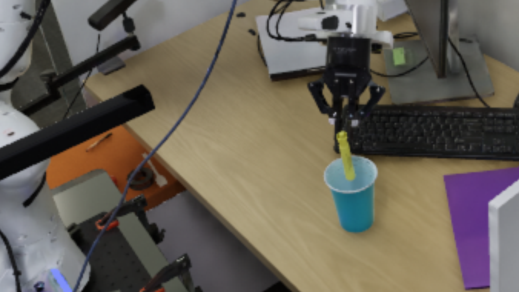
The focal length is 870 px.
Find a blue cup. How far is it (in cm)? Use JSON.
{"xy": [355, 203], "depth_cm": 153.2}
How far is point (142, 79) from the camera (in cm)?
209.9
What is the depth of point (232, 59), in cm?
211.6
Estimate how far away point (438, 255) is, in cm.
151.5
